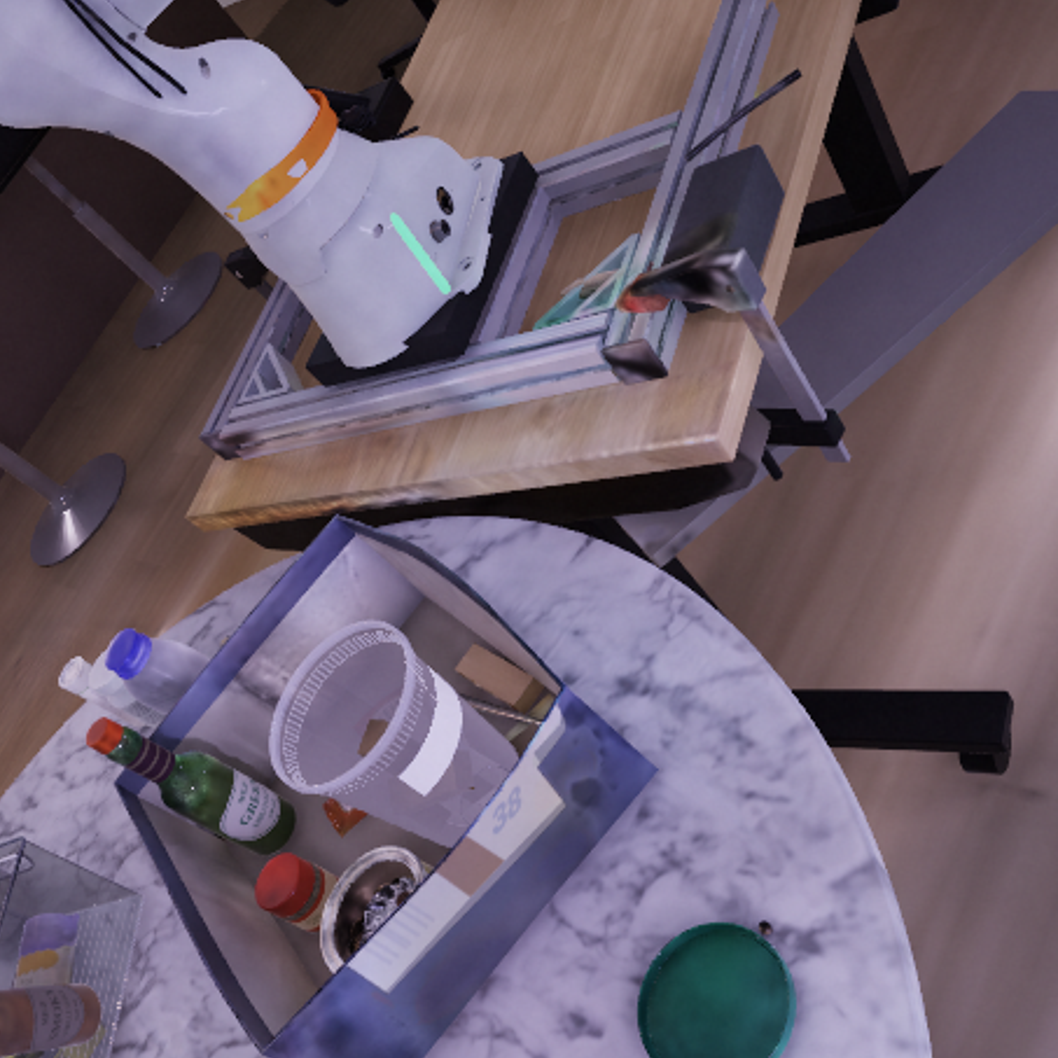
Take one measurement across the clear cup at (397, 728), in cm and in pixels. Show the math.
Physical size ≈ 9.6 cm
Opposite edges: (340, 800), (439, 677)
Size in pixels = sqrt((439 - 340)^2 + (800 - 677)^2) = 158 px
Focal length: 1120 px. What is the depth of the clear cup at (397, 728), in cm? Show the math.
Distance = focal length * physical size / size in pixels = 1120 * 9.6 / 158 = 68.1 cm
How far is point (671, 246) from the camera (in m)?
0.810
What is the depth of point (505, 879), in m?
0.673
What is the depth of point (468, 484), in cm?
91.5
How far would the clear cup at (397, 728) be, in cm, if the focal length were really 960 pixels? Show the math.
Distance = focal length * physical size / size in pixels = 960 * 9.6 / 158 = 58.3 cm
